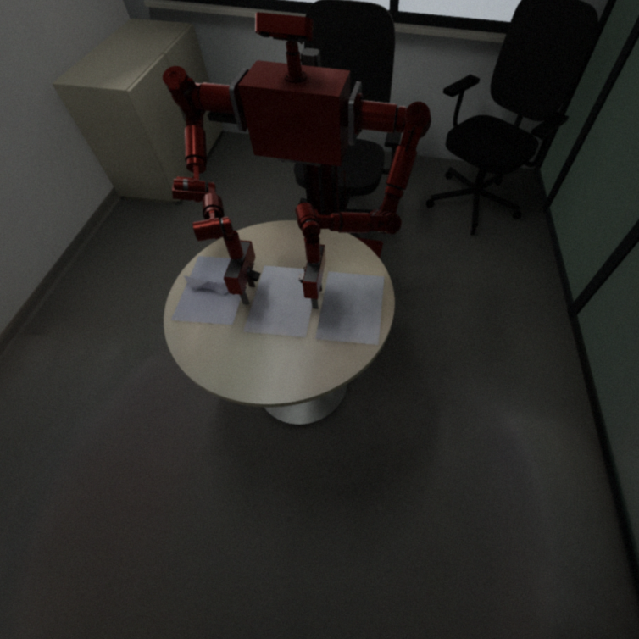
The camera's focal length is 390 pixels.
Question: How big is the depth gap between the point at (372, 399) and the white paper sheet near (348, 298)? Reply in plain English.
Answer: 0.51 metres farther.

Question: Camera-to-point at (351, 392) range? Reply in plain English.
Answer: The camera is 1.89 metres from the point at (351, 392).

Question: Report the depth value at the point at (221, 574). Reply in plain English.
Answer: It's about 1.52 metres away.

